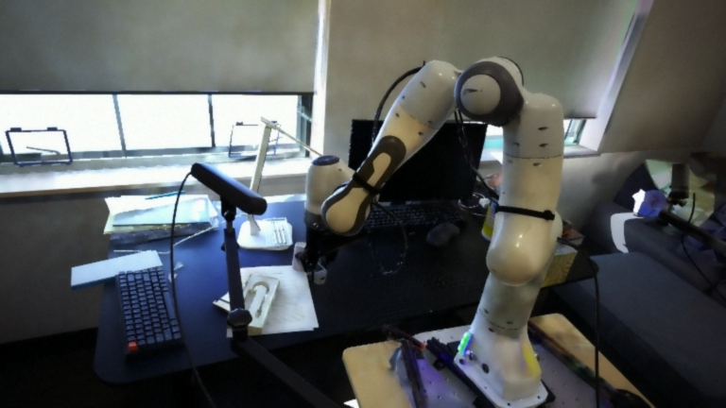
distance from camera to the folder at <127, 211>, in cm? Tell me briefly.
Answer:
About 144 centimetres from the camera.
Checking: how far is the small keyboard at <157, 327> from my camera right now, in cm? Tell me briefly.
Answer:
Approximately 105 centimetres.
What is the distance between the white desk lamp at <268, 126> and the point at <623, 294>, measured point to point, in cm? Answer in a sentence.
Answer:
That's roughly 169 centimetres.
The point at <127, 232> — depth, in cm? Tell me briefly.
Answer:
139 centimetres.
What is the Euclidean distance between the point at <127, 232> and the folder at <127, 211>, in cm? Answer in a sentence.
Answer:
I'd say 9 centimetres.
